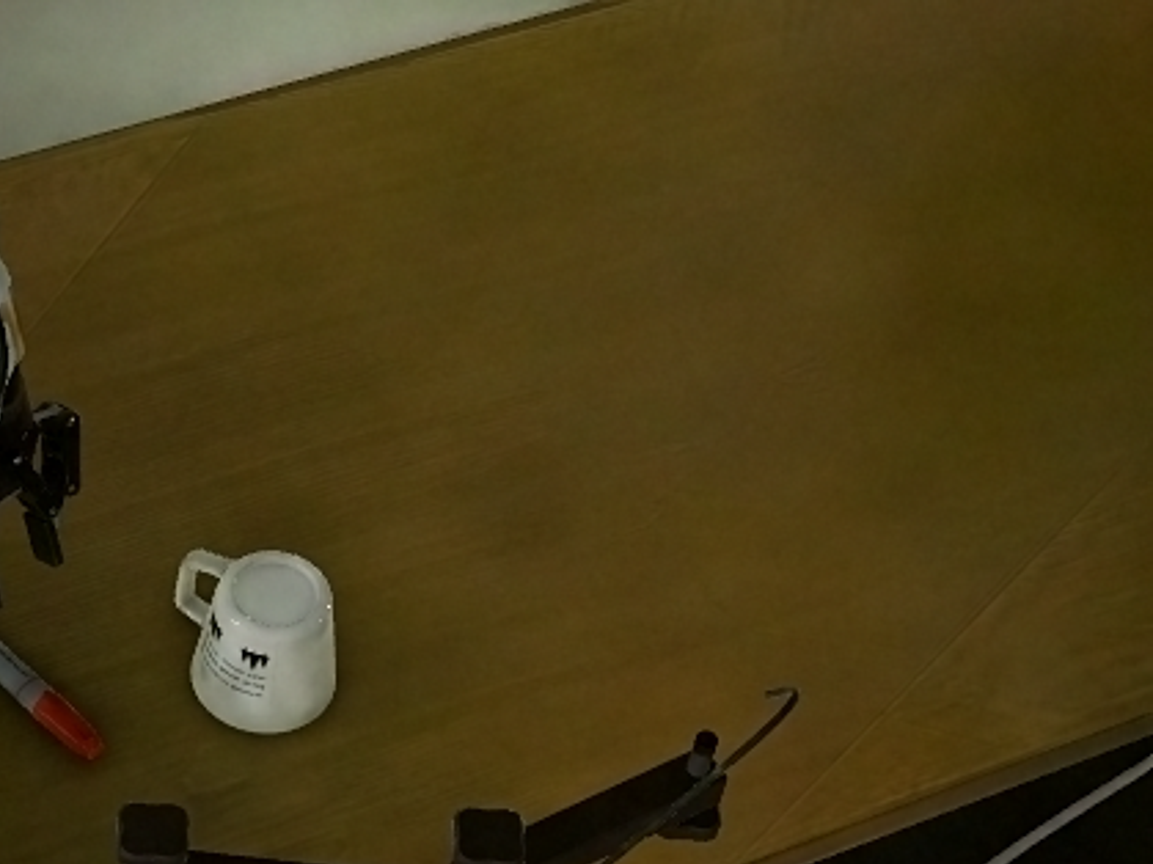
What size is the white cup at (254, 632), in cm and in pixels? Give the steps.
Real size ≈ 11.7 cm
Opposite edges: (254, 553), (254, 731)
Apparent size = 731 - 553 = 178 px
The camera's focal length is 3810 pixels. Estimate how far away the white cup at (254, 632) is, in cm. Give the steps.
Distance = focal length × real size / apparent size = 3810 × 11.7 / 178 = 250.4 cm
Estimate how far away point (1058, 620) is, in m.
2.636
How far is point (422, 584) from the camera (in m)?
2.585
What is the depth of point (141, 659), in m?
2.514
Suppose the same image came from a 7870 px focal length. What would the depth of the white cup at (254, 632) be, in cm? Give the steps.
Distance = focal length × real size / apparent size = 7870 × 11.7 / 178 = 517.3 cm
